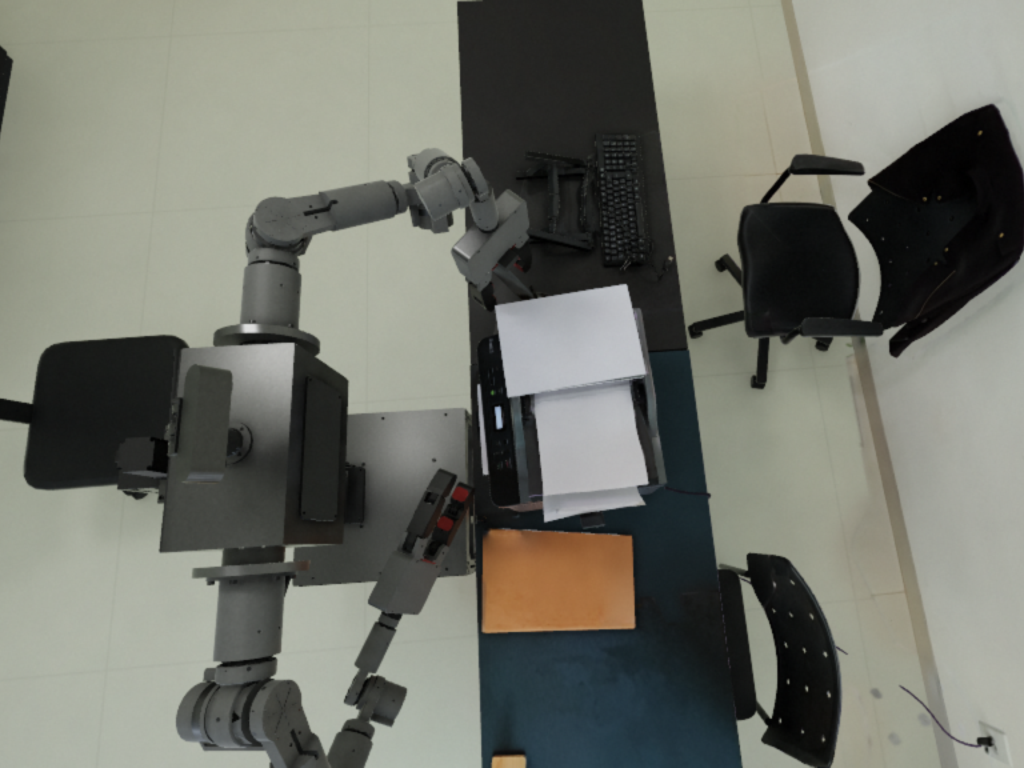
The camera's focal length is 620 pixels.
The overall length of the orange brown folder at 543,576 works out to 37 cm.
